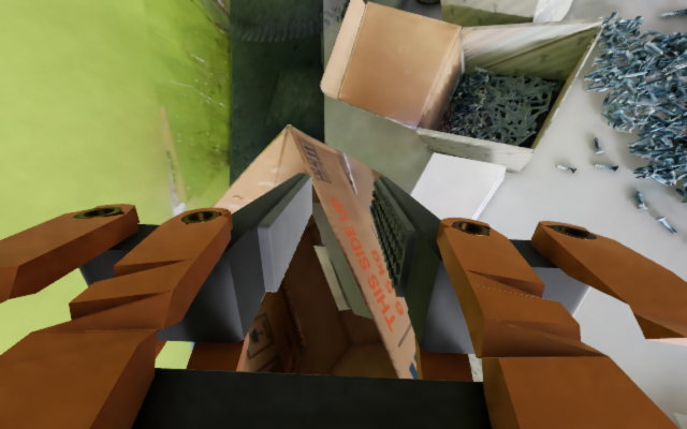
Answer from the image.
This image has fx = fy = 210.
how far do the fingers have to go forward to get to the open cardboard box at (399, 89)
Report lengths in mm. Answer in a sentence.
To be level with the open cardboard box at (399, 89), the gripper must still advance 208mm.
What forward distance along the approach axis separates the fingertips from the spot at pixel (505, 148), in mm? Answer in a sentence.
Depth-wise, along the approach, the spot at pixel (505, 148) lies in front of the fingers by 134mm.
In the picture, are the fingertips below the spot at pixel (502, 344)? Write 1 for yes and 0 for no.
0.
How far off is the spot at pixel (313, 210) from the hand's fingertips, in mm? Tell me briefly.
The spot at pixel (313, 210) lies roughly 196mm from the fingertips.
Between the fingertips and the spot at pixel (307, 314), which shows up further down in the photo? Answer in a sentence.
In the photo, the spot at pixel (307, 314) appears further down.
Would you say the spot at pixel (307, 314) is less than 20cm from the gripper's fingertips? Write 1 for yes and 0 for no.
0
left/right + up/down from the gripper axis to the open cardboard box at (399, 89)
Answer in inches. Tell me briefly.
It's 2.8in right and 3.3in up.
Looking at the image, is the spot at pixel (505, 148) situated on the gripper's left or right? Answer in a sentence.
In the photo, the spot at pixel (505, 148) is found to the right of the gripper.
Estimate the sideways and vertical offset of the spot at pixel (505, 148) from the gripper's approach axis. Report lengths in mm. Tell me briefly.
You'd move 174mm right and 15mm up.
